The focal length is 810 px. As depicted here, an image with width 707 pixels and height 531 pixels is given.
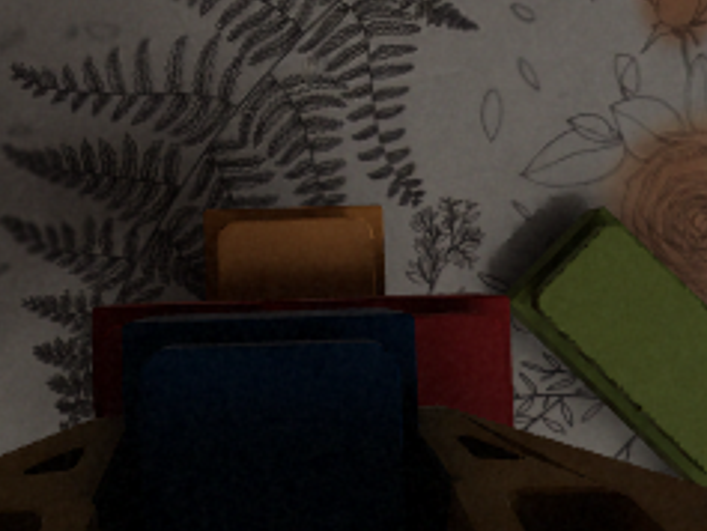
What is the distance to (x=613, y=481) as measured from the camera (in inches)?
3.05

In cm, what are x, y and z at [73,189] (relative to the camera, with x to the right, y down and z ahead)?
(-7.0, -1.9, 19.4)

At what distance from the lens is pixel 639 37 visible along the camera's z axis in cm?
20.9

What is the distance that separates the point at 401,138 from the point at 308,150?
0.023 m

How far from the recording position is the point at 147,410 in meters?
0.080

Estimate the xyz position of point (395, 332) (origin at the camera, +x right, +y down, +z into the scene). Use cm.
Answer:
(0.4, 0.7, 8.8)

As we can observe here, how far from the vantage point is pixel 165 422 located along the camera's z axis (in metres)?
0.080

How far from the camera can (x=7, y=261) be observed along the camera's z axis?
0.192 meters

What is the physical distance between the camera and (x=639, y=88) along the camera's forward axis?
0.686 ft

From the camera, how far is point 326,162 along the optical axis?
201mm

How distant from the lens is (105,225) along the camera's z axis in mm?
195

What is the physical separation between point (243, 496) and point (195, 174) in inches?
5.06

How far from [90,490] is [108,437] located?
0.011 m

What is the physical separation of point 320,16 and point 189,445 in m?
0.145

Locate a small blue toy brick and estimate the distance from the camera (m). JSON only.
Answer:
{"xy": [323, 487], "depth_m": 0.081}
